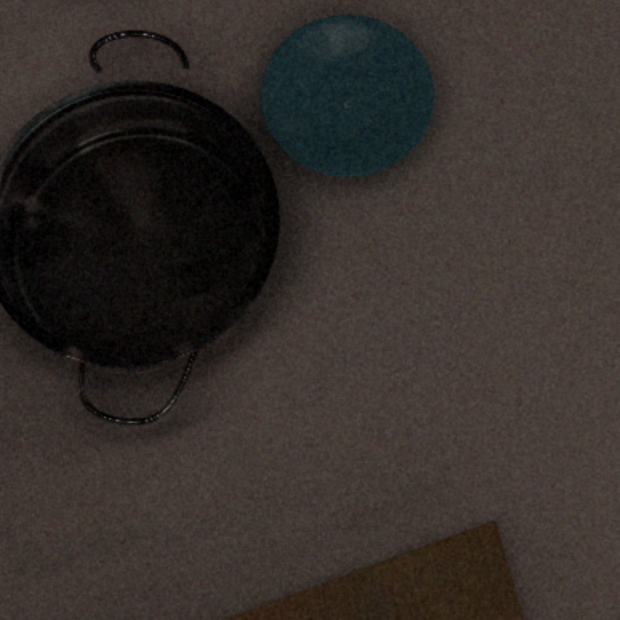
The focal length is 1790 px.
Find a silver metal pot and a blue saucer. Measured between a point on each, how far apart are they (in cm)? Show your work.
Silver metal pot: pixel (186, 197), depth ≈ 61.0 cm
Blue saucer: pixel (316, 80), depth ≈ 62.4 cm
Difference across the image ≈ 6.0 cm
Depth difference = 62.4 − 61.0 = 1.4 cm
Total distance = √(difference across the image² + depth difference²) = √(6.0² + 1.4²) = 6.2 cm
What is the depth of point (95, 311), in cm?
59.8
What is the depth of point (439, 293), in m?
0.601
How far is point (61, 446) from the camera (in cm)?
58.5
